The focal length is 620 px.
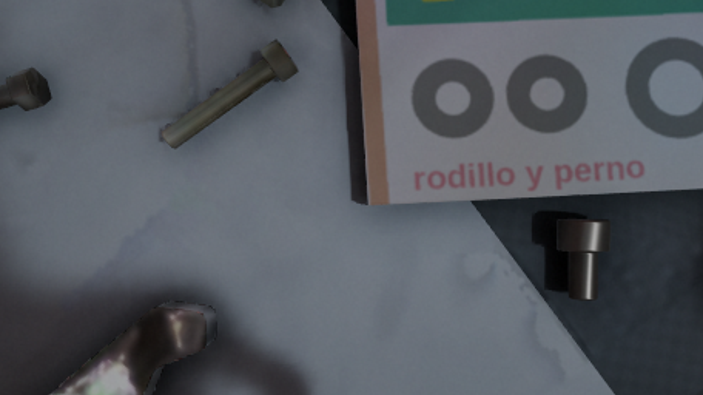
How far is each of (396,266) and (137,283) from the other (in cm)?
6.5

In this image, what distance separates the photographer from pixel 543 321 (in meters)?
0.155

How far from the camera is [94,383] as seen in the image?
15.3 cm

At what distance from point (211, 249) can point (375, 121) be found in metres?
0.053

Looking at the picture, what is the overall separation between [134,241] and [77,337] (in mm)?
28

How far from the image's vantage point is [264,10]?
0.161 m

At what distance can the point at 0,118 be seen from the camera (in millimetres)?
164

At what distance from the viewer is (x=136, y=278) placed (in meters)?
0.162

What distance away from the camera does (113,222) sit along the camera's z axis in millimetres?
162

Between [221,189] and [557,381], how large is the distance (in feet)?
0.326

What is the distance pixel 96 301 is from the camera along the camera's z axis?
163 mm

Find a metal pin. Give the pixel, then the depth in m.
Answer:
(592,238), 0.142 m

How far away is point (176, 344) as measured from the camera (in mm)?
152

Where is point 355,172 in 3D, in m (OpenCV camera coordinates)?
(0.001, -0.007, 0.159)

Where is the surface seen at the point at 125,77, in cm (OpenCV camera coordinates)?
(-5.6, -3.0, 16.3)
